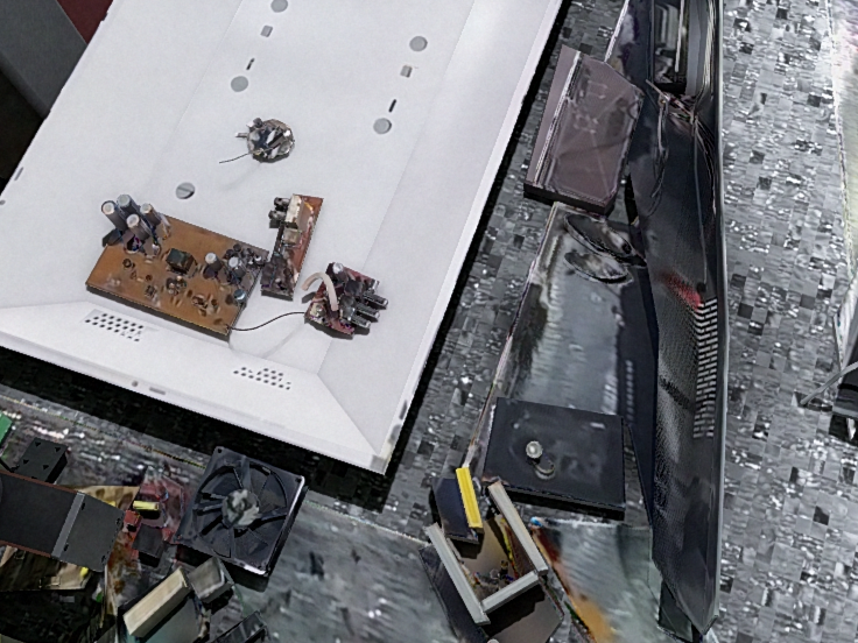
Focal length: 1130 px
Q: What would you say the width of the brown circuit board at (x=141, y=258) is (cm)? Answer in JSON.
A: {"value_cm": 8.5}
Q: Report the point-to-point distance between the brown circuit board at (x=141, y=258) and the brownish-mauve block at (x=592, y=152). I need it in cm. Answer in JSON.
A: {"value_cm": 42.6}
